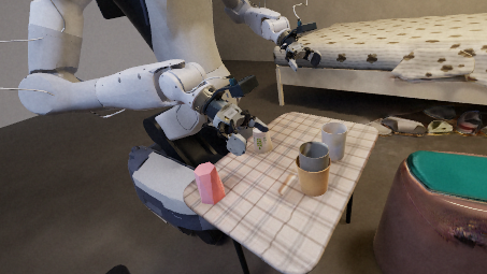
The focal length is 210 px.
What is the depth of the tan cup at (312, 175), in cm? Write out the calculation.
Physical span ≈ 7.5 cm
Endpoints: (297, 175), (328, 177)
Apparent span = √((328 − 297)² + (177 − 175)²) = 31 px
Depth = focal length × physical span ÷ apparent span = 210 × 7.5 ÷ 31 = 50.8 cm
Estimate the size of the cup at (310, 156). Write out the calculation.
Physical span ≈ 6.9 cm
Endpoints: (298, 156), (328, 156)
Apparent span = 328 − 298 = 30 px
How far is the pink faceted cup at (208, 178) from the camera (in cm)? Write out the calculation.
Physical span ≈ 11.3 cm
Endpoints: (204, 163), (215, 203)
Apparent span = √((215 − 204)² + (203 − 163)²) = 41 px
Depth = focal length × physical span ÷ apparent span = 210 × 11.3 ÷ 41 = 57.9 cm
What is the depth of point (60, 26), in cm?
48.9
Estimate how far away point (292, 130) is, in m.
0.850
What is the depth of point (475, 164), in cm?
62.8
